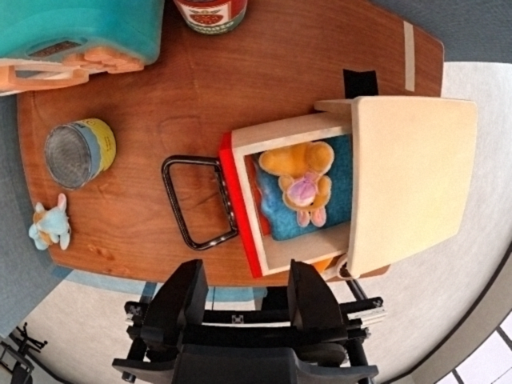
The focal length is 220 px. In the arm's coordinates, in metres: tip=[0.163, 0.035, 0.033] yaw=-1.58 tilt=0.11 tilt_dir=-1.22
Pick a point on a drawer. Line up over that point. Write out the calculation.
Drawer: at (243, 210)
Spot straight below the gripper: (242, 224)
Error right in the picture ≈ 0.002 m
Error up in the picture ≈ 0.012 m
Picture right, in the arm's axes = (cos(yaw), sin(yaw)) = (cos(-1.58), sin(-1.58)) = (-0.009, -1.000)
Picture up, in the arm's axes = (-sin(yaw), cos(yaw)) = (1.000, -0.009)
Move = error right * picture right + error up * picture up = 0.002 * (-0.009, -1.000) + 0.012 * (1.000, -0.009) = (0.012, -0.002) m
Target = tip + move = (0.163, 0.035) + (0.012, -0.002) = (0.175, 0.033) m
Length of the move = sqrt(0.012^2 + (-0.002)^2) = 0.012 m
Lined up to begin with (within 0.02 m)? 0.012 < 0.02, so yes
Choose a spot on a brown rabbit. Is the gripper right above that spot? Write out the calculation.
Brown rabbit: at (303, 193)
Spot straight below the gripper: (242, 224)
Error right in the picture ≈ 0.043 m
Error up in the picture ≈ 0.024 m
Picture right, in the arm's axes = (cos(yaw), sin(yaw)) = (cos(-1.58), sin(-1.58)) = (-0.009, -1.000)
Picture up, in the arm's axes = (-sin(yaw), cos(yaw)) = (1.000, -0.009)
Move = error right * picture right + error up * picture up = 0.043 * (-0.009, -1.000) + 0.024 * (1.000, -0.009) = (0.024, -0.043) m
Target = tip + move = (0.163, 0.035) + (0.024, -0.043) = (0.187, -0.008) m
Length of the move = sqrt(0.024^2 + (-0.043)^2) = 0.049 m
Lined up (within 0.02 m)? 0.049 >= 0.02, so no
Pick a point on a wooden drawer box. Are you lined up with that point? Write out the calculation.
Wooden drawer box: at (409, 205)
Spot straight below the gripper: (242, 224)
Error right in the picture ≈ 0.135 m
Error up in the picture ≈ 0.014 m
Picture right, in the arm's axes = (cos(yaw), sin(yaw)) = (cos(-1.58), sin(-1.58)) = (-0.009, -1.000)
Picture up, in the arm's axes = (-sin(yaw), cos(yaw)) = (1.000, -0.009)
Move = error right * picture right + error up * picture up = 0.135 * (-0.009, -1.000) + 0.014 * (1.000, -0.009) = (0.013, -0.135) m
Target = tip + move = (0.163, 0.035) + (0.013, -0.135) = (0.176, -0.100) m
Length of the move = sqrt(0.013^2 + (-0.135)^2) = 0.136 m
Lined up (within 0.02 m)? 0.136 >= 0.02, so no
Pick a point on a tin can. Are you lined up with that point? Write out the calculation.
Tin can: at (94, 154)
Spot straight below the gripper: (242, 224)
Error right in the picture ≈ -0.133 m
Error up in the picture ≈ 0.053 m
Picture right, in the arm's axes = (cos(yaw), sin(yaw)) = (cos(-1.58), sin(-1.58)) = (-0.009, -1.000)
Picture up, in the arm's axes = (-sin(yaw), cos(yaw)) = (1.000, -0.009)
Move = error right * picture right + error up * picture up = -0.133 * (-0.009, -1.000) + 0.053 * (1.000, -0.009) = (0.054, 0.133) m
Target = tip + move = (0.163, 0.035) + (0.054, 0.133) = (0.217, 0.168) m
Length of the move = sqrt(0.054^2 + 0.133^2) = 0.144 m
Lined up (within 0.02 m)? 0.144 >= 0.02, so no
